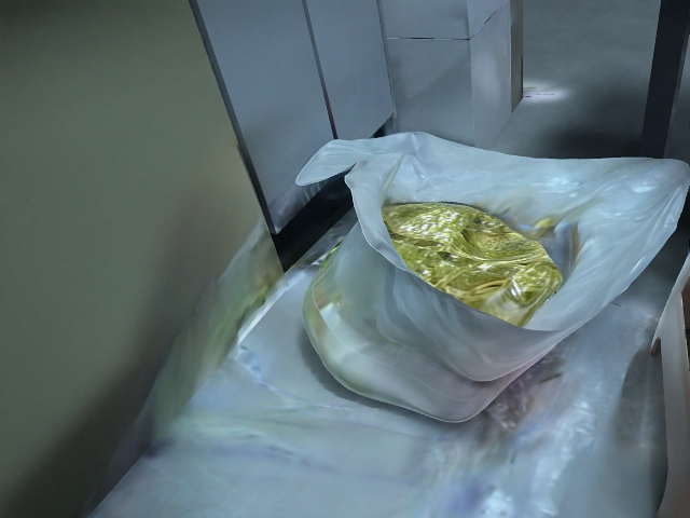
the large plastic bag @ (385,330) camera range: 80.3 centimeters
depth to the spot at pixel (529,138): 134.1 centimeters
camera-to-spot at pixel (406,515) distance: 73.0 centimeters
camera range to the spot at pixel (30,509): 73.4 centimeters
